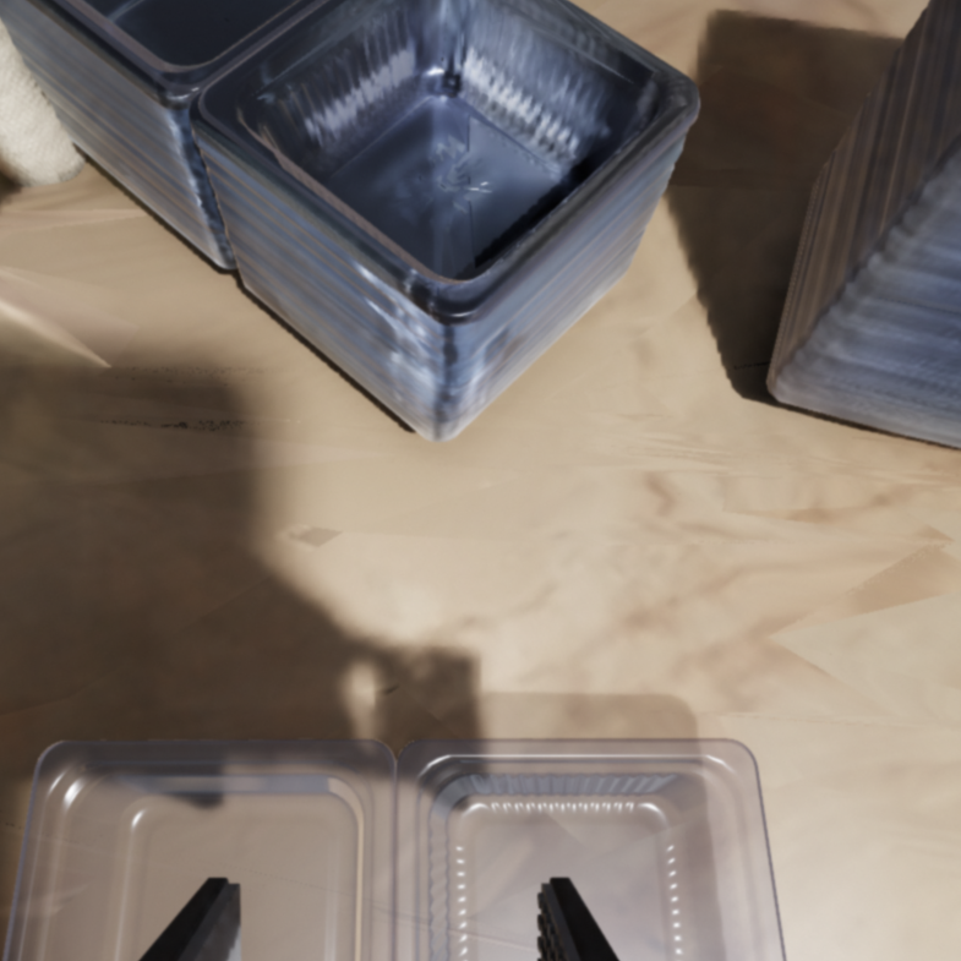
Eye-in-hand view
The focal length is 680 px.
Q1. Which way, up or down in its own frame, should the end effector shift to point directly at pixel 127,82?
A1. Up

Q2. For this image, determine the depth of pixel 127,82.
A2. About 19.7 cm

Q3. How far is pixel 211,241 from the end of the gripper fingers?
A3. About 22.4 cm

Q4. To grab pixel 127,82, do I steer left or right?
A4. Left

